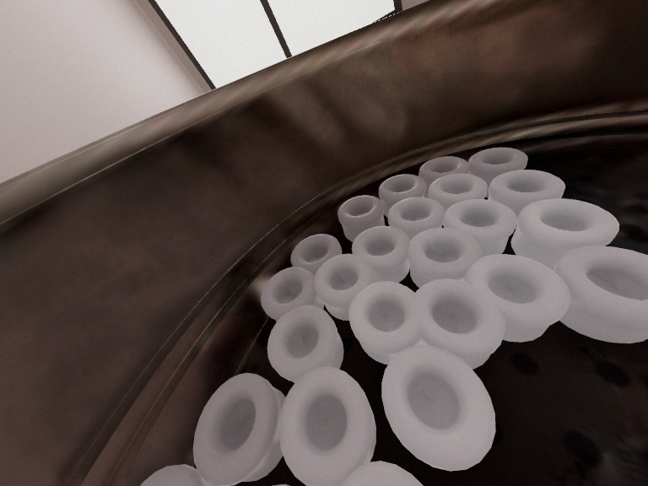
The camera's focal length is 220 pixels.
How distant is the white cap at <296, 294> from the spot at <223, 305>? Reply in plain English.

The distance of the spot at <223, 305> from the white cap at <296, 294> is about 3.0 cm.

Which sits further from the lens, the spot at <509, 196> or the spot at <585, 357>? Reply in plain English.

Given the spot at <585, 357> and the spot at <509, 196>, the farther one from the lens is the spot at <509, 196>.

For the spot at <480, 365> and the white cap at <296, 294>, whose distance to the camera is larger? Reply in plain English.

Of the pair the spot at <480, 365> and the white cap at <296, 294>, the one farther out is the white cap at <296, 294>.

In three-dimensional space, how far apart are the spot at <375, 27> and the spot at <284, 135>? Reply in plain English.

The spot at <375, 27> and the spot at <284, 135> are 5.8 cm apart.

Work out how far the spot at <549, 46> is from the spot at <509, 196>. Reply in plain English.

The spot at <509, 196> lies at a distance from the spot at <549, 46> of about 7.7 cm.

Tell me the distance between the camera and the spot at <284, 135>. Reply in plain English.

The spot at <284, 135> is at a depth of 9.1 cm.

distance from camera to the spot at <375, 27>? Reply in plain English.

The distance between the lens and the spot at <375, 27> is 8.9 cm.

